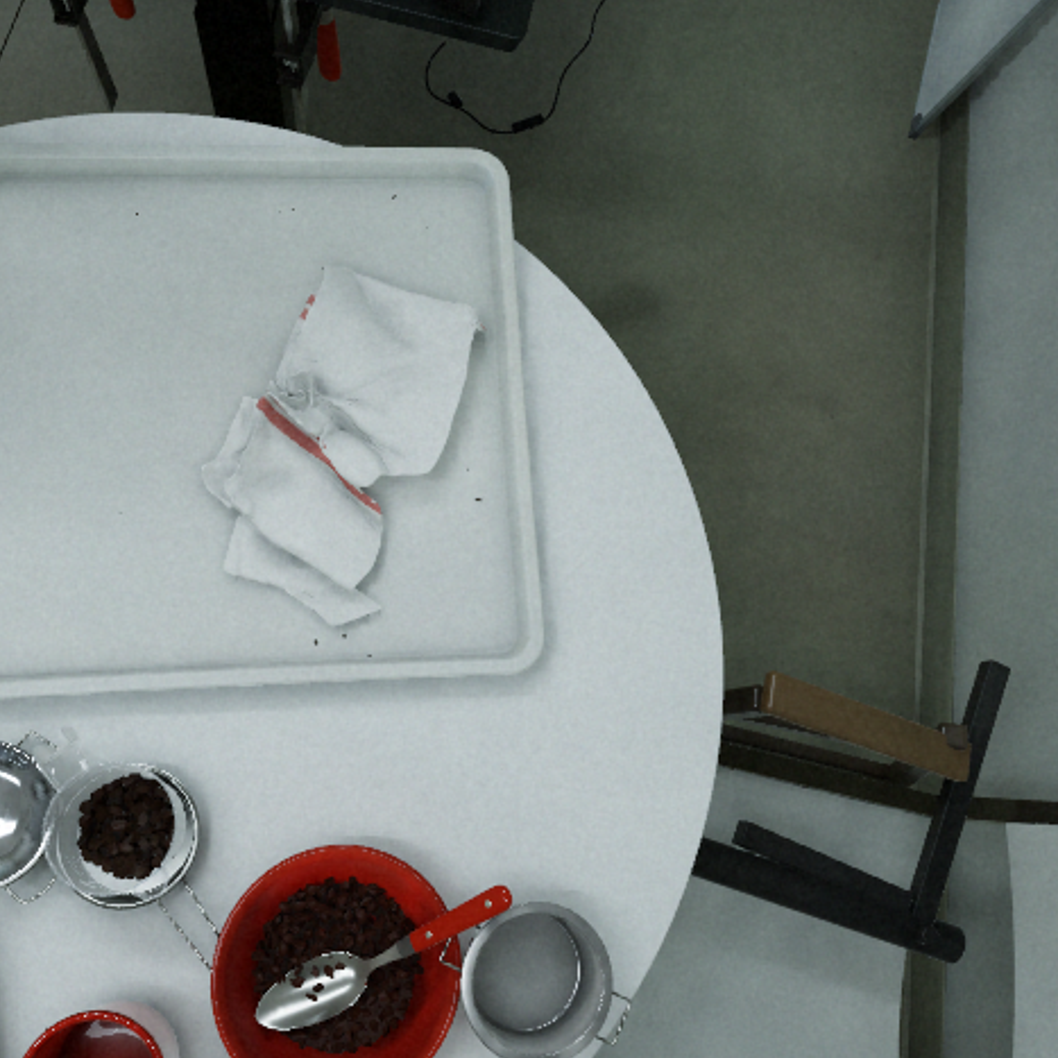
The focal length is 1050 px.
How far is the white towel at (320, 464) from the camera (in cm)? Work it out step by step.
Physical span ~ 26.2 cm
Edges: (274, 584), (389, 285)
Span in the image = sqrt((389 - 274)**2 + (584 - 285)**2) = 320 px
Depth = focal length * physical span / span in the image = 1050 * 26.2 / 320 = 86.0 cm
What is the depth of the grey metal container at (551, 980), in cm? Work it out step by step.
Physical span ~ 10.1 cm
Edges: (469, 1020), (608, 953)
Span in the image = sqrt((608 - 469)**2 + (1020 - 953)**2) = 154 px
Depth = focal length * physical span / span in the image = 1050 * 10.1 / 154 = 68.9 cm
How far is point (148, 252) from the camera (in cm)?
86.3
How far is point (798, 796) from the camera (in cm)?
115.4
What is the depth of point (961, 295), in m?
1.688
